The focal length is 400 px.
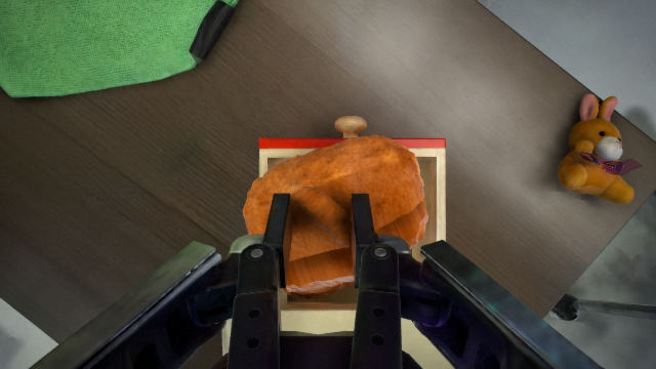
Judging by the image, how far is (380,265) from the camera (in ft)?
0.419

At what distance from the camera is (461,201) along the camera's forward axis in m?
0.331

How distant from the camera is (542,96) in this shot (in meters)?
0.323

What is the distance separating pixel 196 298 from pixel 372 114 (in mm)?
238

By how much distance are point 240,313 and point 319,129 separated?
242mm

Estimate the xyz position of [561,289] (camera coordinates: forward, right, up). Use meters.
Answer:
(0.331, 0.192, -0.086)

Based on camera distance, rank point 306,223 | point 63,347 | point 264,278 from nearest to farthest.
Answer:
1. point 63,347
2. point 264,278
3. point 306,223

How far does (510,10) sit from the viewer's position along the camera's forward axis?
39.37 inches

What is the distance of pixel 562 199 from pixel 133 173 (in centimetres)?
35.7

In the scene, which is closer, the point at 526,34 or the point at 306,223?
the point at 306,223

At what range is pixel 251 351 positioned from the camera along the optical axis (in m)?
0.095

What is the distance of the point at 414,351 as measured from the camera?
0.228 metres

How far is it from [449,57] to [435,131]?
60 millimetres

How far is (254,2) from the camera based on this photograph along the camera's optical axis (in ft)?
1.082

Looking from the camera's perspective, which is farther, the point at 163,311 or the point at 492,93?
the point at 492,93

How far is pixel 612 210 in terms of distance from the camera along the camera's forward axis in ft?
1.068

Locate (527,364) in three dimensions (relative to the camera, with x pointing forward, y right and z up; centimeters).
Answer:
(9.6, 4.8, -4.3)
